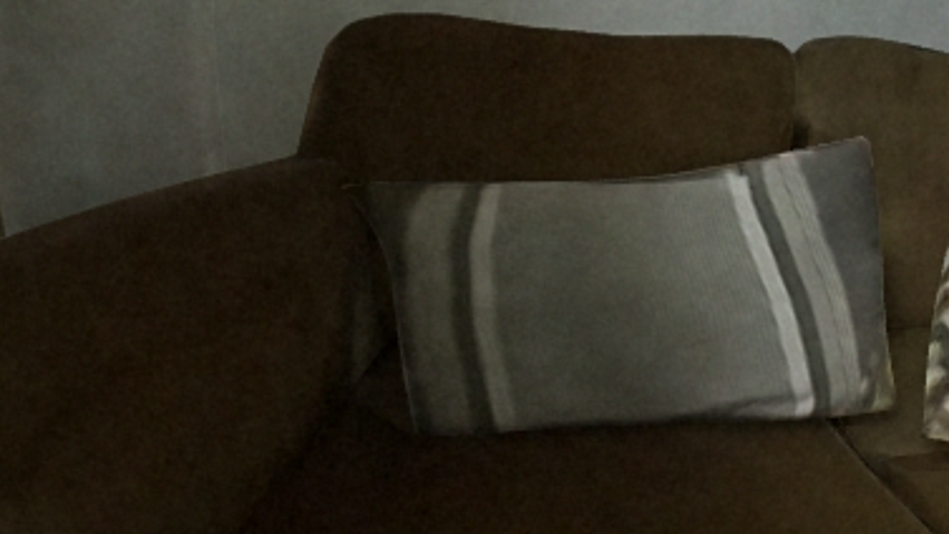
Check whether the width of the grey striped pillow at (x=544, y=346) is under 600 mm.
Yes
What distance separates the grey striped pillow at (x=544, y=346) from the camera?
740 mm
